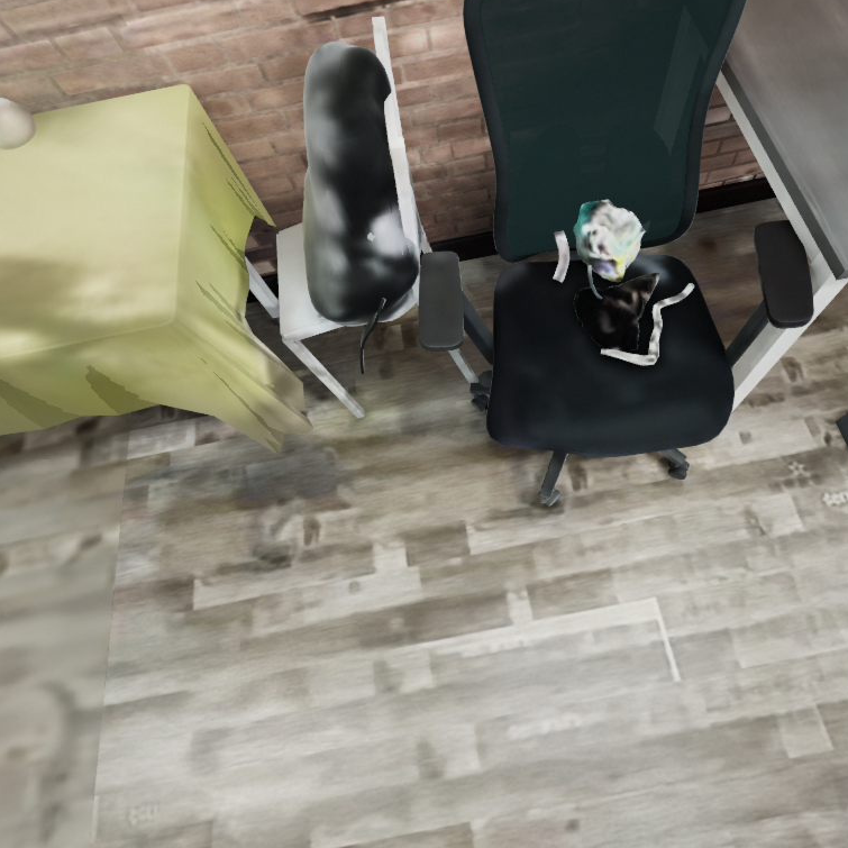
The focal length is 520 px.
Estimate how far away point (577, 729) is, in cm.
128.6
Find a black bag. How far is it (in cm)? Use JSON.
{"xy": [347, 229], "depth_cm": 101.9}
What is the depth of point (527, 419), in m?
1.146
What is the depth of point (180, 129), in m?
1.092
